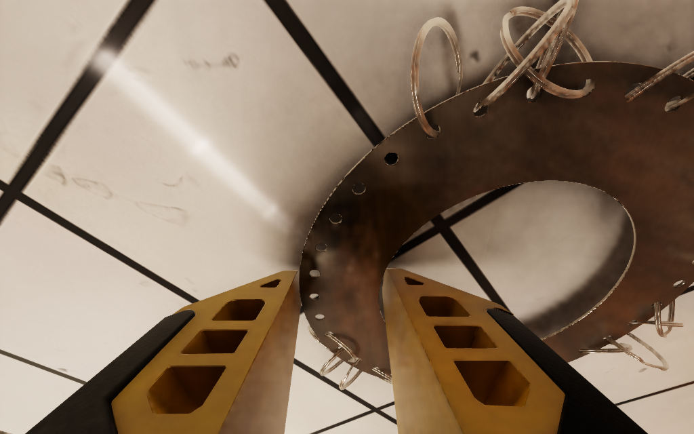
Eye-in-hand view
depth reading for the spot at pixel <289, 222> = 3.7 inches
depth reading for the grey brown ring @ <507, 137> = 2.5 inches
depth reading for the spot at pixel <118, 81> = 2.7 inches
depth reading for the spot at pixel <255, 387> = 2.0 inches
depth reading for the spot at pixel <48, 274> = 4.1 inches
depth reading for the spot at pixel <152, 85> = 2.8 inches
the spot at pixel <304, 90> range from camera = 2.8 inches
